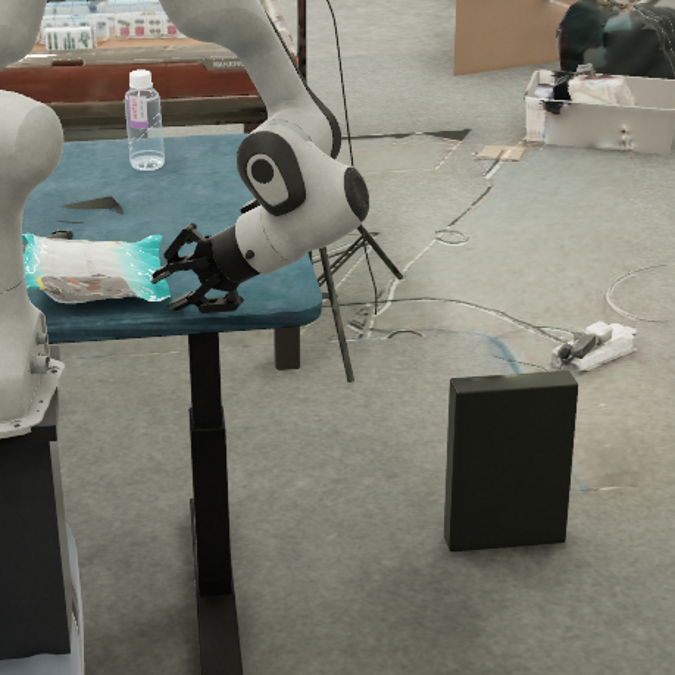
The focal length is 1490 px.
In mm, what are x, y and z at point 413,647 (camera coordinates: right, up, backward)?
(134, -544, -2642)

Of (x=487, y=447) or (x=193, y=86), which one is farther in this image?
(x=193, y=86)

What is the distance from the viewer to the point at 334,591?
9.122 ft

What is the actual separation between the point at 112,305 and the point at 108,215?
0.321m

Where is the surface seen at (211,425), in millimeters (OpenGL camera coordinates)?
(-215, -150, -2546)

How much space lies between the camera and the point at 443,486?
3.090 m

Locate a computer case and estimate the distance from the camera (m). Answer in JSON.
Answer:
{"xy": [494, 502], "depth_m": 2.845}

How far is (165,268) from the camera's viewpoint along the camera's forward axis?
206.8cm

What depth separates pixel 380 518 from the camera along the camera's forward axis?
2.988 metres

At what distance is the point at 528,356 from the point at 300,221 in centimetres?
174.5

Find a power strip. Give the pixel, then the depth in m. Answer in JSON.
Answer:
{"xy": [615, 346], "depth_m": 3.565}

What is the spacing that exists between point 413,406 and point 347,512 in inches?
17.40

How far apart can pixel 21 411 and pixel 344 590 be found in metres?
1.126

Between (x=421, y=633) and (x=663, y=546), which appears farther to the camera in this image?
(x=663, y=546)

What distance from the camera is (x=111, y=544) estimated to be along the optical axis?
9.539ft

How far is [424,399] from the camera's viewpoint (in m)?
3.401

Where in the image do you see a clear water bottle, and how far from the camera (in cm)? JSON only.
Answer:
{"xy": [144, 136], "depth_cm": 253.2}

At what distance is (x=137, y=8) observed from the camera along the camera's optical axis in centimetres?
343.4

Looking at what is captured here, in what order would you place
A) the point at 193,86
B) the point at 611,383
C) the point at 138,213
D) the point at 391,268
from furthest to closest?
the point at 391,268, the point at 611,383, the point at 193,86, the point at 138,213

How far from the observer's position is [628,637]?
266.9 centimetres
